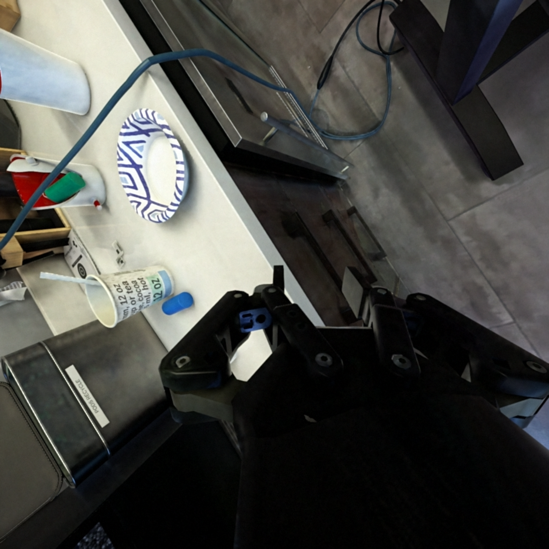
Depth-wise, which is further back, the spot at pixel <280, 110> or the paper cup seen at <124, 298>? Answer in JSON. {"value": "spot at pixel <280, 110>"}
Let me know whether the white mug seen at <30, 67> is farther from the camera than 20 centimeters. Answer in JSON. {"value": true}
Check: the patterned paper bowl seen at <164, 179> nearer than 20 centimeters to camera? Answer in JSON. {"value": false}
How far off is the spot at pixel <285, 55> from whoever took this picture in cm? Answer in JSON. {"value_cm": 100.3}
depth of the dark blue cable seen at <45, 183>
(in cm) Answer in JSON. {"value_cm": 36.4}
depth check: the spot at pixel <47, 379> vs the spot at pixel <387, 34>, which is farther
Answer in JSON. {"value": "spot at pixel <387, 34>"}
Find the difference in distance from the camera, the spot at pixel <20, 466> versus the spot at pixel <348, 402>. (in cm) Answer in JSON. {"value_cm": 31.5}
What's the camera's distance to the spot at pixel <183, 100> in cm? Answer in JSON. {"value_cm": 36.6}
